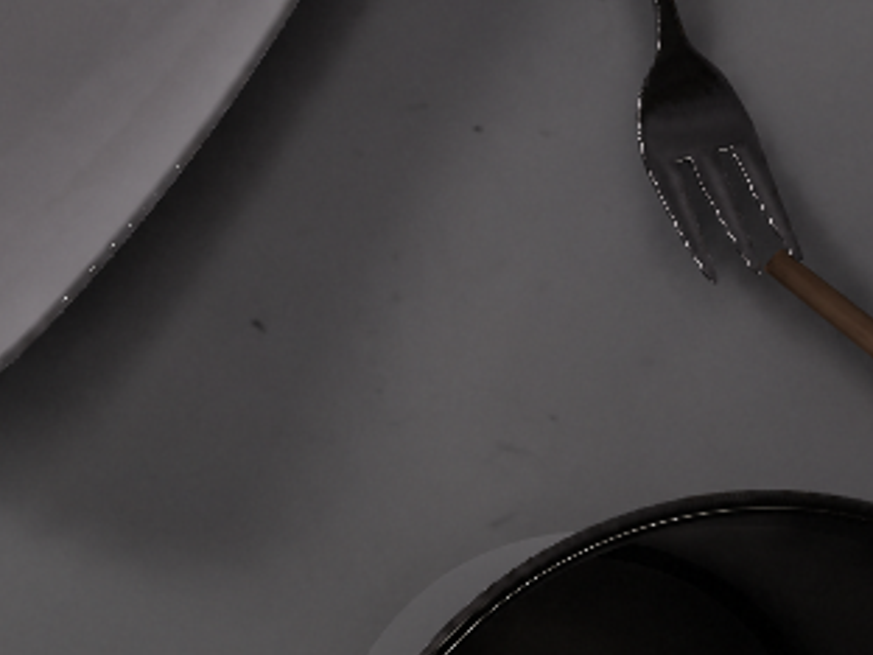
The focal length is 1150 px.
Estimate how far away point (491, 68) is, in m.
0.236
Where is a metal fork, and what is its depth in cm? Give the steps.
Position in the image: (692, 99)
Edges: (638, 146), (743, 107)
Size in pixels = √((743 - 638)² + (146 - 107)²) = 112 px
Actual size ≈ 2.4 cm
Depth = focal length · actual size / size in pixels = 1150 · 2.4 / 112 = 24.6 cm
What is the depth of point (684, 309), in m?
0.233
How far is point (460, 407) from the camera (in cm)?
22.9
